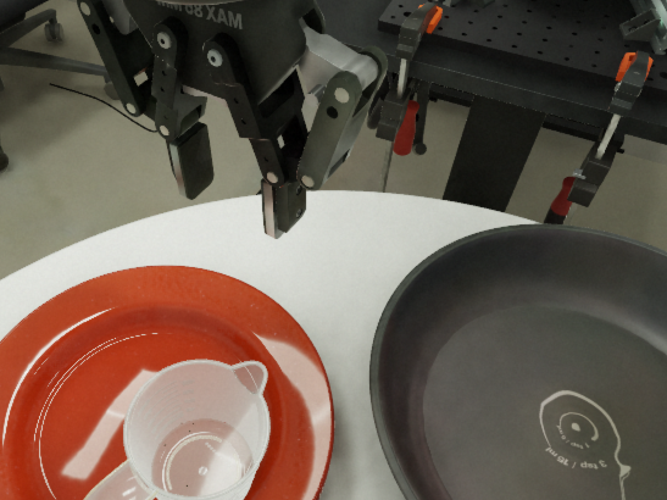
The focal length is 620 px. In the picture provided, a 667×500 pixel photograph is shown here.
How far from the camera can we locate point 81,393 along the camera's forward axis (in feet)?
1.442

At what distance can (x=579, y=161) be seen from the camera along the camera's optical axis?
71.75 inches

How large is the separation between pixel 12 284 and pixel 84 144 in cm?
131.1

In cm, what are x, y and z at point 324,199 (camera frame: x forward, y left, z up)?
(60.9, 1.1, 4.9)

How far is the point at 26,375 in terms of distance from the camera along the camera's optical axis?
1.408ft

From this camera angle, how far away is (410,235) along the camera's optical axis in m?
0.588

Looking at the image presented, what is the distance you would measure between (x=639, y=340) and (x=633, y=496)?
5.26 inches

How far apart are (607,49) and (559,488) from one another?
0.436m

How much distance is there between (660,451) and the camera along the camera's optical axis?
46.5 centimetres

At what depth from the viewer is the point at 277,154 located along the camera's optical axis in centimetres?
25.5

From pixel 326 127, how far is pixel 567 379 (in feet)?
1.161

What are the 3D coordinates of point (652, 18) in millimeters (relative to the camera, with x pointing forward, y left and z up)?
(653, -312, 229)

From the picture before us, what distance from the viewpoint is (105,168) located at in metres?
1.646

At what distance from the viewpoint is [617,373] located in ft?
1.654
